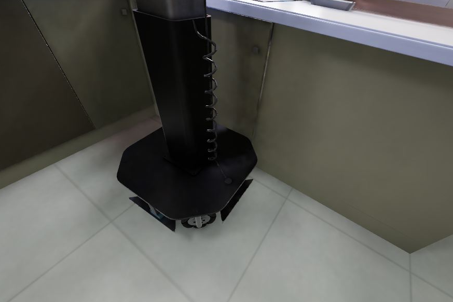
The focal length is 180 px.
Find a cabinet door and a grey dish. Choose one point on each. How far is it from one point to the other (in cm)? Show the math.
Cabinet door: pixel (66, 15), depth ≈ 79.4 cm
Grey dish: pixel (341, 5), depth ≈ 78.9 cm
Difference across the image ≈ 118.4 cm
Depth difference = 79.4 − 78.9 = 0.5 cm
Total distance = √(difference across the image² + depth difference²) = √(118.4² + 0.5²) = 118.4 cm
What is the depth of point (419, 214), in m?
0.74
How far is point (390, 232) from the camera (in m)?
0.86
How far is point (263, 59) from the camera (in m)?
0.74
